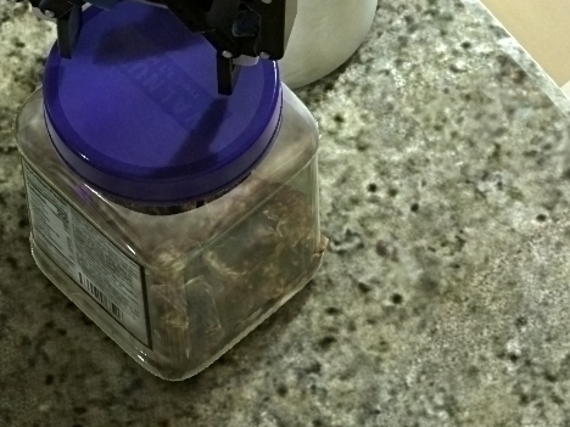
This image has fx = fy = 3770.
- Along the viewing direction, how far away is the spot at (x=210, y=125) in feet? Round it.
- around 6 feet
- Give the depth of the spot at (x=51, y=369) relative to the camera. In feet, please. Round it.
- around 6 feet
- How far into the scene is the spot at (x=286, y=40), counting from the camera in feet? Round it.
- around 6 feet
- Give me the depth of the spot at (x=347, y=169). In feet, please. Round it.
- around 6 feet
